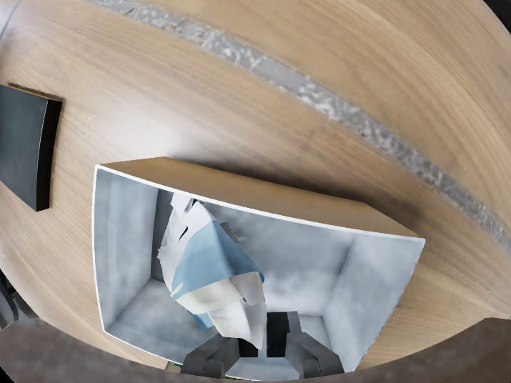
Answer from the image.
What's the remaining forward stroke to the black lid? 5.3 centimeters.
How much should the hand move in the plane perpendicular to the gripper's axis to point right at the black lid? Left: 23.8 centimeters and up: 10.8 centimeters.
